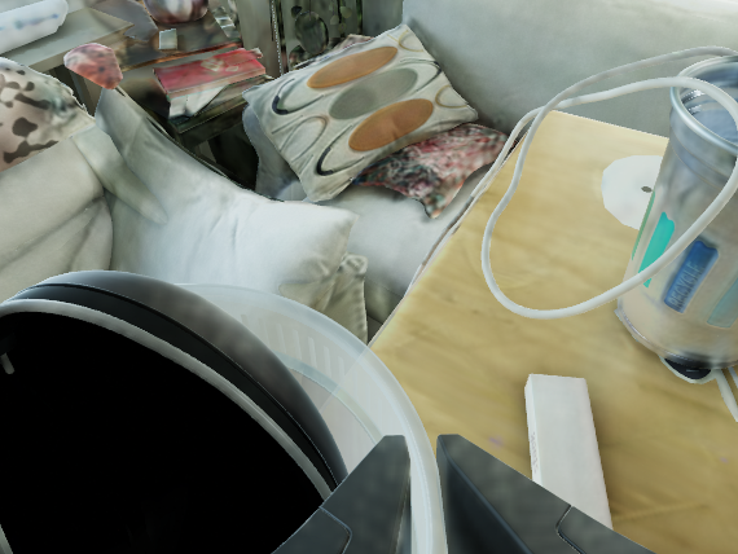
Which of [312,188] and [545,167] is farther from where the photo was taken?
[312,188]

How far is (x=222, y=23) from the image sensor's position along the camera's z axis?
141.4cm

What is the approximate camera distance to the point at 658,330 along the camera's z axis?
28.4 centimetres

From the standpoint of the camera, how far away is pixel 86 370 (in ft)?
0.453

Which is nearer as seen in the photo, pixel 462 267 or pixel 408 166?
pixel 462 267

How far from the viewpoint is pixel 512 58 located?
126.1 centimetres

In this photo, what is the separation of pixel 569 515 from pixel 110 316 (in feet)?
0.262

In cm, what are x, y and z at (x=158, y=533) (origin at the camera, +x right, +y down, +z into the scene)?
(-6.5, 7.9, 17.1)

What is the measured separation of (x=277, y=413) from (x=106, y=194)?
1281 millimetres

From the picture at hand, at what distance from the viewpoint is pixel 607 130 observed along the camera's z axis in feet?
1.471

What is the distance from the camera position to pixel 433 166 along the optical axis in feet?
4.038

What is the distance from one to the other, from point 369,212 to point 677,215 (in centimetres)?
95.0

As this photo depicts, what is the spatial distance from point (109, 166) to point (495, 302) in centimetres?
110.3

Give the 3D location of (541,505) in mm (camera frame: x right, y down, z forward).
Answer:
(22, 29, 71)

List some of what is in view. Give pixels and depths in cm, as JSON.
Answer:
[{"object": "papers", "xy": [194, 100], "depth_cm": 130.2}, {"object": "patterned cushion", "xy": [333, 114], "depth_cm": 120.3}, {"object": "flowered cushion", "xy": [18, 111], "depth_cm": 104.1}, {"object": "white cable", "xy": [682, 241], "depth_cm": 19.9}, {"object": "mottled cushion", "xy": [425, 175], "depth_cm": 121.0}]

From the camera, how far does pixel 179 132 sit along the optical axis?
1252 millimetres

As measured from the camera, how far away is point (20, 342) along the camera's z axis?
122mm
